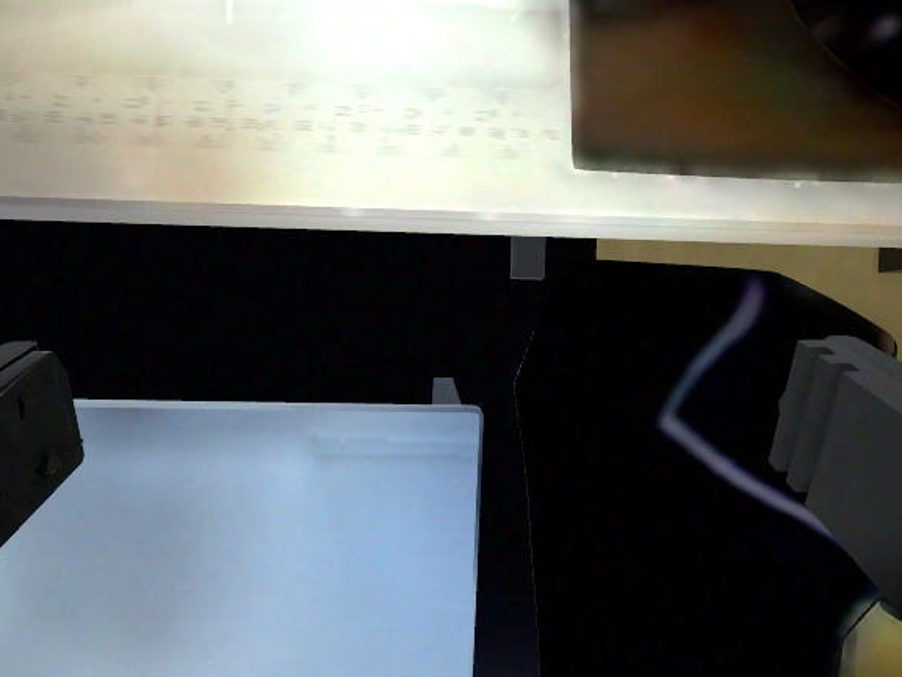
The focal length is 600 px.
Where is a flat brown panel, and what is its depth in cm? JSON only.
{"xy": [661, 72], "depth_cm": 21.9}
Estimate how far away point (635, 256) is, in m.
0.772
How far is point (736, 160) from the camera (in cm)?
22.0
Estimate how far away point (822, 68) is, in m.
0.220
